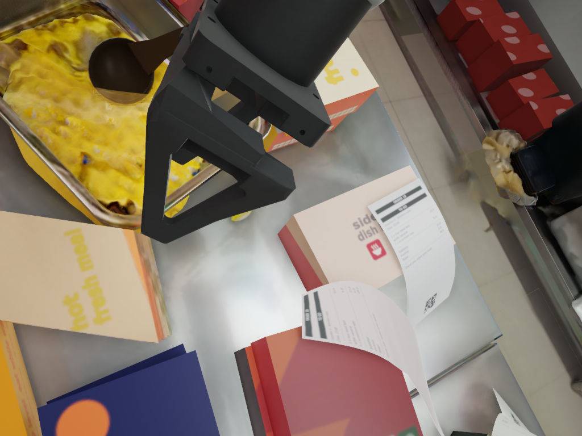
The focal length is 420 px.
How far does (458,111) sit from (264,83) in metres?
1.864

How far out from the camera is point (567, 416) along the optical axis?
1.489 m

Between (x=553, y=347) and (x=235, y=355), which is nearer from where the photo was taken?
(x=235, y=355)

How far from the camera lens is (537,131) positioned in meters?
1.470

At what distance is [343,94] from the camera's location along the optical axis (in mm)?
461

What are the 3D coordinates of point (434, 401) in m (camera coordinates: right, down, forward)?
(0.167, 0.213, 0.492)

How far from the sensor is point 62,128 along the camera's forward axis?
41.2cm

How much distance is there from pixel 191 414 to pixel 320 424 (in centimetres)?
9.8

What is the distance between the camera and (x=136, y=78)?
1.579 feet

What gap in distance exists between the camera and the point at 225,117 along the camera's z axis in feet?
0.564

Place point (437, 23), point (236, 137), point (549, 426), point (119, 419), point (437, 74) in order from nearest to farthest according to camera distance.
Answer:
point (236, 137), point (119, 419), point (549, 426), point (437, 23), point (437, 74)

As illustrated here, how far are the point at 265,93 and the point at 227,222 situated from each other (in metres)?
0.326

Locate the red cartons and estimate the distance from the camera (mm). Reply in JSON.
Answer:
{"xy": [507, 55], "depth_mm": 1486}

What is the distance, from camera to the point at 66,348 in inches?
15.36

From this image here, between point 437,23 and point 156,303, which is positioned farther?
point 437,23

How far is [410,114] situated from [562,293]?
33.95 inches

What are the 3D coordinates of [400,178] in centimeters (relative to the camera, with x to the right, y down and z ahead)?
(13.0, -4.7, 50.1)

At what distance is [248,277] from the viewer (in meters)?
0.468

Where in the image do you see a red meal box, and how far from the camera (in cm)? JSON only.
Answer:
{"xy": [362, 352], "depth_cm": 35.4}
